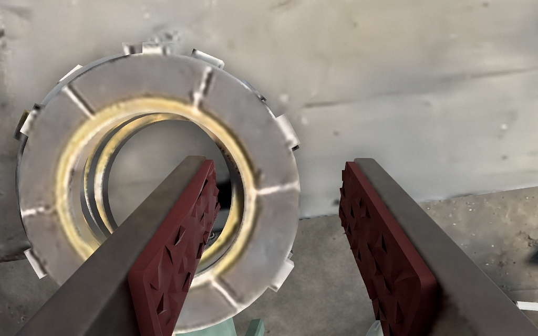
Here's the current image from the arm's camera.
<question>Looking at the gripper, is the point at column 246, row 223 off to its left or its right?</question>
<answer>left</answer>
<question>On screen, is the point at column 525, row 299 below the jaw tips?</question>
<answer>yes</answer>
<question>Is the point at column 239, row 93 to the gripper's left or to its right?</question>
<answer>left</answer>
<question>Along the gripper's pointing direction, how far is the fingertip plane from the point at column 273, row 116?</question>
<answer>2 cm</answer>
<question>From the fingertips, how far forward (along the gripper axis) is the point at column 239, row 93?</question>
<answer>2 cm</answer>
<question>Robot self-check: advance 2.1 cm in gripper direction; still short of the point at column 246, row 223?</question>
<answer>no</answer>
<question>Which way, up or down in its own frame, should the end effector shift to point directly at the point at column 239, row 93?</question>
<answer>up</answer>
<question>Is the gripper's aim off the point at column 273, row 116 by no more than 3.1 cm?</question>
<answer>yes</answer>
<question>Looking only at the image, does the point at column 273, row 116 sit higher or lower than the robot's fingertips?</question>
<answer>higher</answer>
